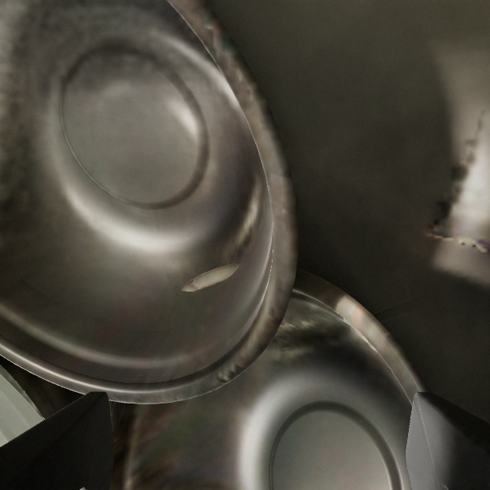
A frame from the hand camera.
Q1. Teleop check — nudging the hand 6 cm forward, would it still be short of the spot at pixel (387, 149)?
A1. Yep.

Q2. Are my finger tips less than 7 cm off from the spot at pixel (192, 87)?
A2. Nope.

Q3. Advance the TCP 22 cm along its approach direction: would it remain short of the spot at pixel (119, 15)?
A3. Nope.

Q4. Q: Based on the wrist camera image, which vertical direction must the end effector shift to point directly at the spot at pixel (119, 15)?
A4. up

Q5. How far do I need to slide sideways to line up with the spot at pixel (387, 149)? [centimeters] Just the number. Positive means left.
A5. -4.0

